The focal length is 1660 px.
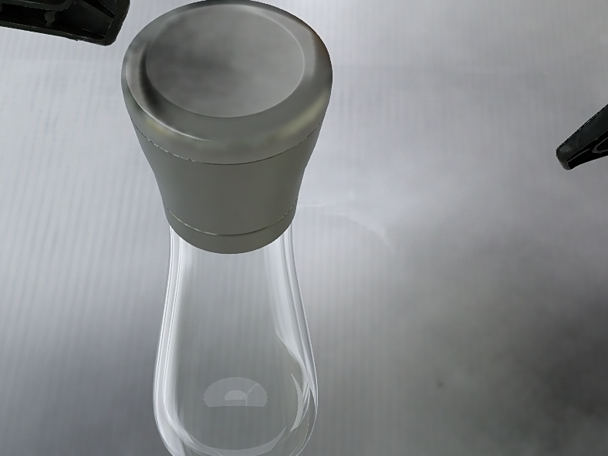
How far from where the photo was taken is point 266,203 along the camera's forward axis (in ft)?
1.695

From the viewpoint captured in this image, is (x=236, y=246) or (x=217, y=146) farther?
(x=236, y=246)

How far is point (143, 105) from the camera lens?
0.491 metres

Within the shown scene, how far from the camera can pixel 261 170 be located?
49.7 centimetres

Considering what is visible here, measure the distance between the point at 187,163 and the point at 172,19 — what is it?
0.050 m

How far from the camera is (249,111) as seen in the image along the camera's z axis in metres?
0.488

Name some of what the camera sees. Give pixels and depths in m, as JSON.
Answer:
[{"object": "glass grinder", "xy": [217, 374], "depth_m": 0.579}, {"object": "grey lid", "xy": [248, 56], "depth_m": 0.504}]

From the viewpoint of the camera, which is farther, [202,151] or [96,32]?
[202,151]

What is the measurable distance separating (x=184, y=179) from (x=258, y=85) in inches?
1.44

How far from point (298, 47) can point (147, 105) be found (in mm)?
51

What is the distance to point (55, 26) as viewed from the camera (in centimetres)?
41.1

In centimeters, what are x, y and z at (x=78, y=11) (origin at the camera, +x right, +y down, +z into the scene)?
(-5.6, -5.3, 41.1)

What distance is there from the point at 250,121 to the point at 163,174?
3.8cm

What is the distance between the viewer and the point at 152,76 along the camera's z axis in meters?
0.498

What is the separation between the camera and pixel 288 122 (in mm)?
487

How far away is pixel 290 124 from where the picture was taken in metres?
0.487

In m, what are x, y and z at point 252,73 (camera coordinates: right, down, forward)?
(-0.015, -0.046, 0.499)
